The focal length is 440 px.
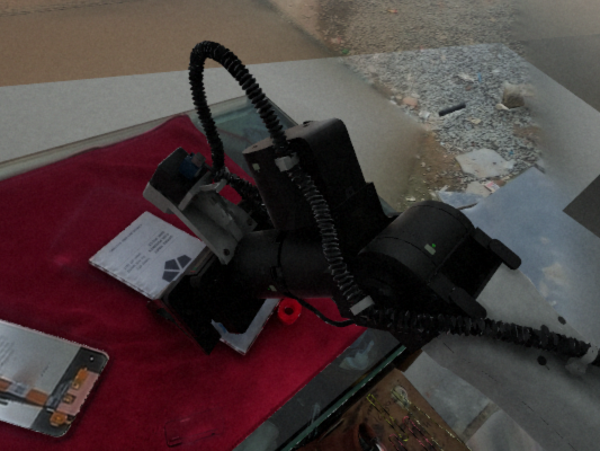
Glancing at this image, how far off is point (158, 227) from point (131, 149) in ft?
0.431

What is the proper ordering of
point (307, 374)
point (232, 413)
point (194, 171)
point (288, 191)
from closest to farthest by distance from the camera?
point (288, 191)
point (194, 171)
point (232, 413)
point (307, 374)

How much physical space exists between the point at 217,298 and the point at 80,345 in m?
0.134

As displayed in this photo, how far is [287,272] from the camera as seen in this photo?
1.050ft

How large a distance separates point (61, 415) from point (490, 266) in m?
0.331

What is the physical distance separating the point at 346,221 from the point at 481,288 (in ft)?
0.287

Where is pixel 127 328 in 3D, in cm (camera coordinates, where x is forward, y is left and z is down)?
(39.6, 15.6, 9.3)

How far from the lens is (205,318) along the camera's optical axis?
358mm

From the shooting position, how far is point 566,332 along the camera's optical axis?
0.799 ft

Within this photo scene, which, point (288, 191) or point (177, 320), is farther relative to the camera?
point (177, 320)

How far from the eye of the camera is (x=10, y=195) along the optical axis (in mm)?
455

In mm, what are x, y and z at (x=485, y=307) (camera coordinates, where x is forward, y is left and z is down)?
(235, -99, 43)

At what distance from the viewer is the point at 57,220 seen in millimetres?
450

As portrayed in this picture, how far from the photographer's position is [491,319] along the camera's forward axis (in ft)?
0.759

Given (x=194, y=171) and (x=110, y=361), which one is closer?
(x=194, y=171)

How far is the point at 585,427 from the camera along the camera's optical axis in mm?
223

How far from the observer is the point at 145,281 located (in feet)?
1.383
